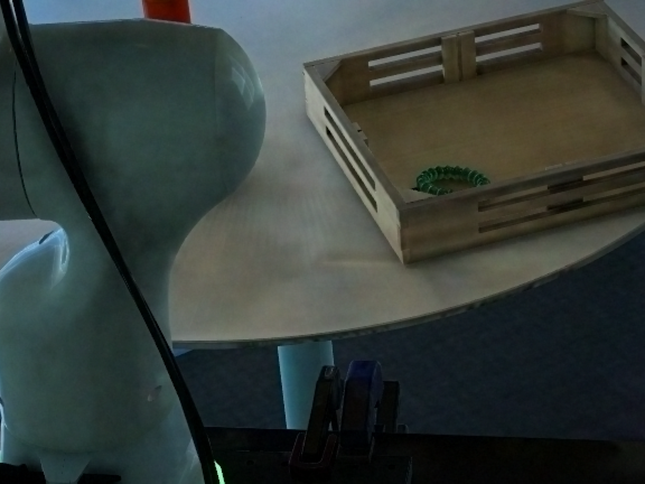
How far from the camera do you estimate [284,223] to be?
1764 millimetres

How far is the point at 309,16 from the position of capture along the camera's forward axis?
2093 millimetres

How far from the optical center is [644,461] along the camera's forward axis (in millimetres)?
1422

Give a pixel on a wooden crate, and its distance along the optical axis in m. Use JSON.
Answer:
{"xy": [570, 140], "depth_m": 1.831}

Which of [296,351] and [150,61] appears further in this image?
[296,351]

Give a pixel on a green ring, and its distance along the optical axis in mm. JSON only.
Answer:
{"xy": [480, 180], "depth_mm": 1768}

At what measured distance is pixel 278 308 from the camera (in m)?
1.656

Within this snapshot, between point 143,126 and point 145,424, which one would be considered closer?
point 143,126

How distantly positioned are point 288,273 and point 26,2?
2.061 feet

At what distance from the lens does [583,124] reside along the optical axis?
6.078ft

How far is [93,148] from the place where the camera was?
1.083 metres

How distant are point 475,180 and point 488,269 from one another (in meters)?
0.123

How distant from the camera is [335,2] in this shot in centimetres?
211.4

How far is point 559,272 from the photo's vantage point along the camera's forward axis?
5.478 feet

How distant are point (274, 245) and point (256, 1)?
1.550 ft

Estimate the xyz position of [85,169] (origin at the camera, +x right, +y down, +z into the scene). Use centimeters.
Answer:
(-12.7, -3.9, 108.9)

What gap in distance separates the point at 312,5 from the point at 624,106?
39.4 centimetres

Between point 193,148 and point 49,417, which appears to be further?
point 49,417

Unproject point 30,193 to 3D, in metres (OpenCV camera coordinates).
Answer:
(-0.159, -0.027, 1.101)
